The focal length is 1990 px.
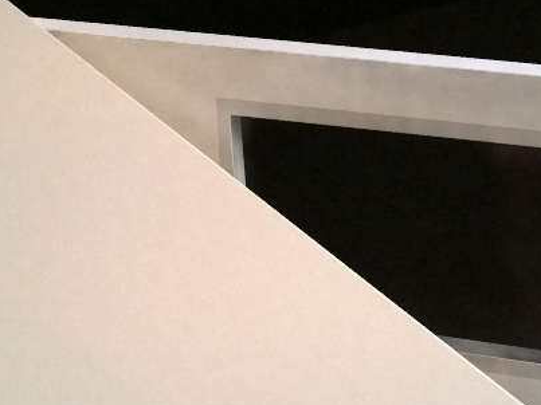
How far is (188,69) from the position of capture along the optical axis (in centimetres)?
63.8

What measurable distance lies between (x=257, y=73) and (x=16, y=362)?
217mm

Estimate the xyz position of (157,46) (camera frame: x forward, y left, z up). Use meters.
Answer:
(0.638, 0.036, 0.050)

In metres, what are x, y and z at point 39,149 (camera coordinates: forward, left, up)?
(0.534, 0.062, 0.014)

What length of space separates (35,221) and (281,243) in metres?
0.064

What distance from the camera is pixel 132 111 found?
0.553 m

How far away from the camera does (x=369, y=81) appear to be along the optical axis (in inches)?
24.32

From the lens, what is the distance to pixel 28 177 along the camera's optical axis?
0.519 m

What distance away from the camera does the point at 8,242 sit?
1.594ft

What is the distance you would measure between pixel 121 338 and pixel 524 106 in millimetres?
206

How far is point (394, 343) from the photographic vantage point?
431 millimetres

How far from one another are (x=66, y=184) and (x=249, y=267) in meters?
0.070

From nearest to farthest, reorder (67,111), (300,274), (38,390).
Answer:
(38,390), (300,274), (67,111)

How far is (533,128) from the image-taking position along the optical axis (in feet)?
1.987

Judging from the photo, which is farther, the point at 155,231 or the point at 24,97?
the point at 24,97

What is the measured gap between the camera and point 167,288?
1.508 feet

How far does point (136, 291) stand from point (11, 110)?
11.8 centimetres

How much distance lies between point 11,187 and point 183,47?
13.5cm

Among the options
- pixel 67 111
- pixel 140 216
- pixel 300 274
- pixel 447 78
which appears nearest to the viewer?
pixel 300 274

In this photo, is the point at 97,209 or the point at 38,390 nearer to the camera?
the point at 38,390

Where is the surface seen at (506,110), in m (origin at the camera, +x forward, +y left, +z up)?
(0.606, -0.072, 0.028)

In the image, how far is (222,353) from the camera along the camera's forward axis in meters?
0.432

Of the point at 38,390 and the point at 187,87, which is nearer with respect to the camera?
the point at 38,390
